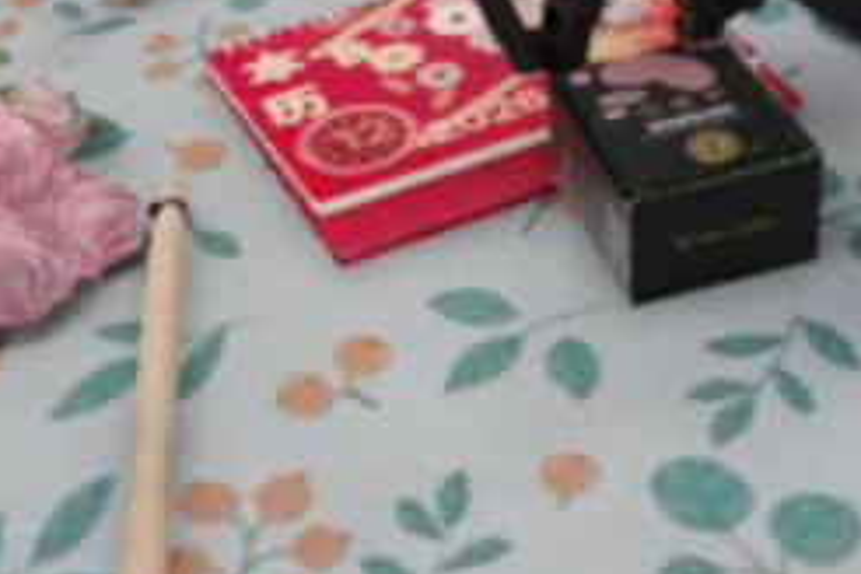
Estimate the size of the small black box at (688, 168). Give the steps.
True span ≈ 9.7 cm
Endpoints: (658, 49), (717, 282)
Apparent span = √((717 − 658)² + (282 − 49)²) = 240 px
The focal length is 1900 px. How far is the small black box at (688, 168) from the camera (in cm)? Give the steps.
Depth = focal length × true span / apparent span = 1900 × 9.7 / 240 = 76.8 cm
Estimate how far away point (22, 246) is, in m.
0.736
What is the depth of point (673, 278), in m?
0.708
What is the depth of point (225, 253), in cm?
78.1
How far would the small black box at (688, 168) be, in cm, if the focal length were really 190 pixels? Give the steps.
Depth = focal length × true span / apparent span = 190 × 9.7 / 240 = 7.7 cm
